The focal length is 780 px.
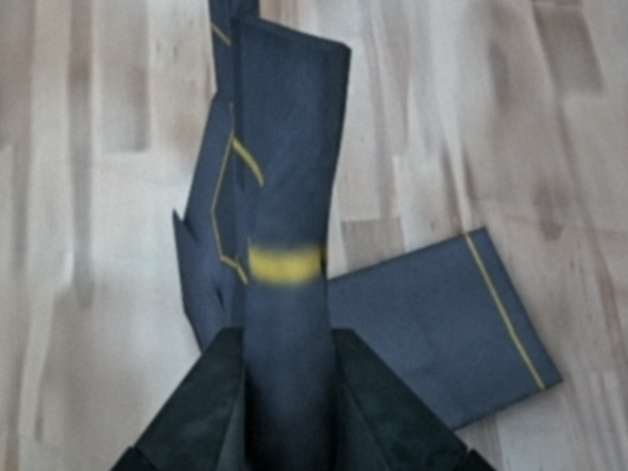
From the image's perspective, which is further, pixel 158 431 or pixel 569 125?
pixel 569 125

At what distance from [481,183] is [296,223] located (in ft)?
1.627

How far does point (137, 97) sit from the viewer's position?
58.7 cm

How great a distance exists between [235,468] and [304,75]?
0.058 metres

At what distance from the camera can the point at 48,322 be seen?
52.6 centimetres

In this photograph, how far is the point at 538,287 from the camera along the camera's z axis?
0.571 metres

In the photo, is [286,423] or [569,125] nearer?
[286,423]

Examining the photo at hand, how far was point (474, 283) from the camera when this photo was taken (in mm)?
561

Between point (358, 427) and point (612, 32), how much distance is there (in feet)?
2.057

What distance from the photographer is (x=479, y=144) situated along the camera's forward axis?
60.3 cm

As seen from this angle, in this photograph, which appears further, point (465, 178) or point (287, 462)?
point (465, 178)

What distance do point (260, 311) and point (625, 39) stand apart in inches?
24.52

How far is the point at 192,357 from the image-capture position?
52.9 centimetres

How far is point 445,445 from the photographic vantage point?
0.090m

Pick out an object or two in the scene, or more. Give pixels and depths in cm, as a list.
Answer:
- denim trousers [278, 147]: 12.1 cm

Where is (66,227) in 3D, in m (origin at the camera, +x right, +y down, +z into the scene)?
(-0.178, -0.006, 0.548)

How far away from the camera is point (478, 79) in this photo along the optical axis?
2.039 ft

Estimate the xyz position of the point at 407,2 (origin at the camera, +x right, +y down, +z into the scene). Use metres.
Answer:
(0.076, -0.191, 0.639)
